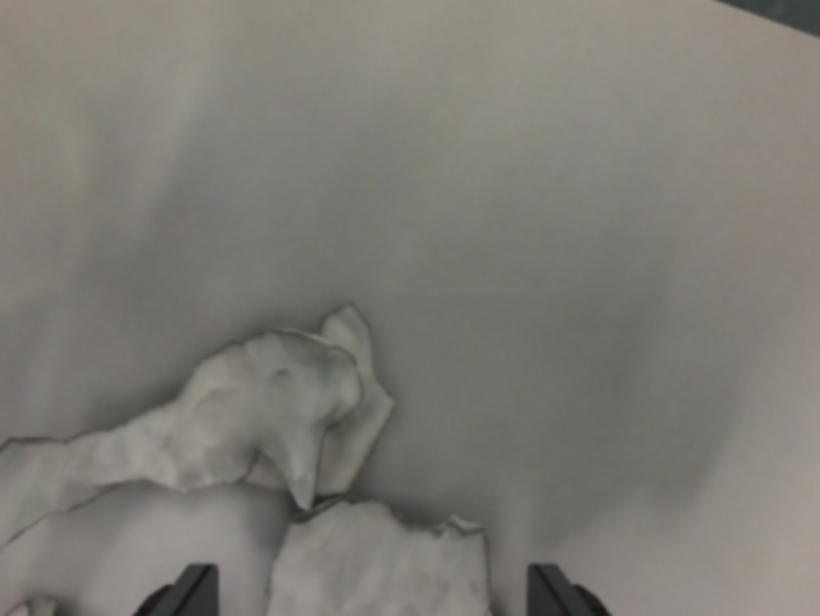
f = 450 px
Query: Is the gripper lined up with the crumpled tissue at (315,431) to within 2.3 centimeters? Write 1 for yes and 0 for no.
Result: 0
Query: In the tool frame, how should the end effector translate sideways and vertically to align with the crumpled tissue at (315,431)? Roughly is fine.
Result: left 2 centimeters, up 4 centimeters
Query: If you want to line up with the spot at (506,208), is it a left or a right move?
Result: right
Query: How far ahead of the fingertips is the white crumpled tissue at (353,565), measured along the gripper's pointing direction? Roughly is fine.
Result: 1 centimeter
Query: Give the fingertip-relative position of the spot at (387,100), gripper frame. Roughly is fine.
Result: right 0 centimeters, up 15 centimeters, forward 2 centimeters
